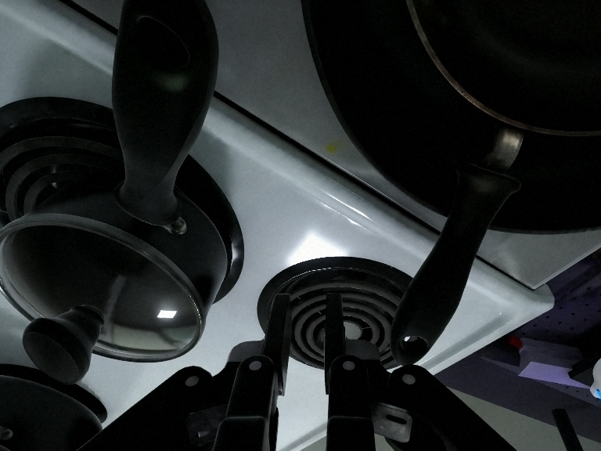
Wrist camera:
**How long would a straight line from the small black saucepan at <167, 130> to point <548, 334> be?
[a] 65.6cm
[b] 143.6cm**
[a] 65.6cm

**How long would a straight line from point <202, 370> to point <121, 424> be?
[a] 0.4cm
[b] 0.7cm
[c] 2.4cm
[d] 1.3cm**
[c] 2.4cm

**How long would a straight line from point <580, 321> to point <250, 236> be?
[a] 54.9cm
[b] 116.8cm**
[a] 54.9cm

